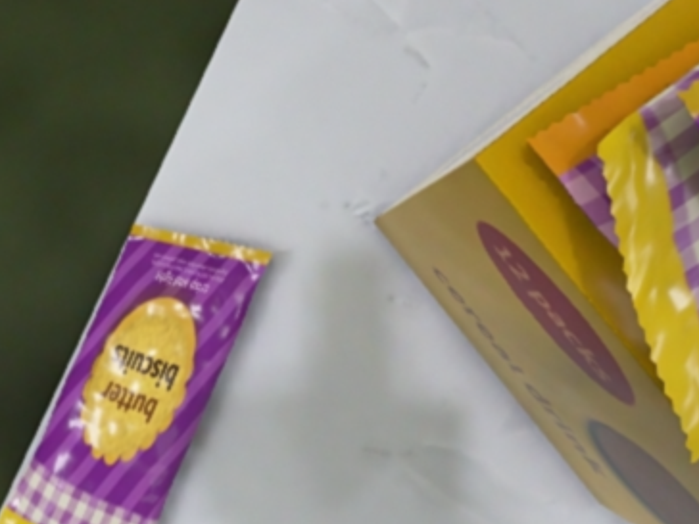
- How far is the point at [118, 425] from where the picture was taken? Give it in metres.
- Around 0.219 m
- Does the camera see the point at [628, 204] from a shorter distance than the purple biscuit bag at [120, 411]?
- Yes
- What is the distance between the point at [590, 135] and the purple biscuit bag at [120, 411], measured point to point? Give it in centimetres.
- Around 21.7 cm
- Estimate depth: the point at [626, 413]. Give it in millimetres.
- Around 187 mm
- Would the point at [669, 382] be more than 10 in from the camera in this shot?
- No
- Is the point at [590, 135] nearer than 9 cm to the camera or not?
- No
